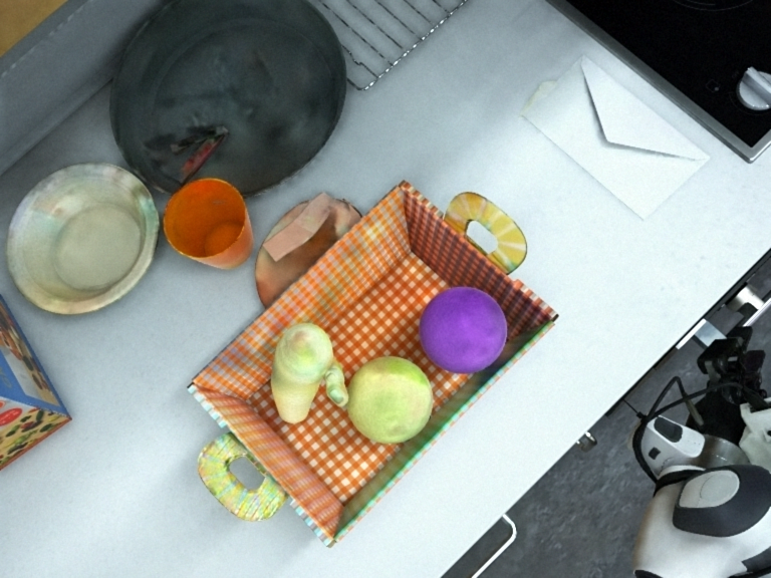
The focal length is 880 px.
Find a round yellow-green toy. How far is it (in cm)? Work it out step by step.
Position in the image: (400, 399)
Endpoints: (389, 356), (389, 443)
Apparent size = 443 − 356 = 87 px
Physical size ≈ 7.2 cm
Depth = focal length × physical size / apparent size = 880 × 7.2 / 87 = 72.8 cm
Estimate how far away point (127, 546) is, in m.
0.81
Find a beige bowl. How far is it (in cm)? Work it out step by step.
Position in the image: (57, 233)
Endpoints: (24, 296), (139, 180)
Apparent size = √((139 − 24)² + (296 − 180)²) = 163 px
Physical size ≈ 15.9 cm
Depth = focal length × physical size / apparent size = 880 × 15.9 / 163 = 85.8 cm
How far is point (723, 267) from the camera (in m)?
0.82
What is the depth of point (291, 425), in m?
0.81
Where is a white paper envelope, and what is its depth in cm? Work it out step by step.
Position in the image: (604, 149)
Endpoints: (547, 81), (676, 188)
Apparent size = √((676 − 547)² + (188 − 81)²) = 168 px
Physical size ≈ 16.9 cm
Depth = focal length × physical size / apparent size = 880 × 16.9 / 168 = 88.5 cm
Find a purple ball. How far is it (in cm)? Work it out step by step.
Position in the image: (453, 335)
Endpoints: (418, 330), (506, 330)
Apparent size = 506 − 418 = 88 px
Physical size ≈ 7.3 cm
Depth = focal length × physical size / apparent size = 880 × 7.3 / 88 = 73.0 cm
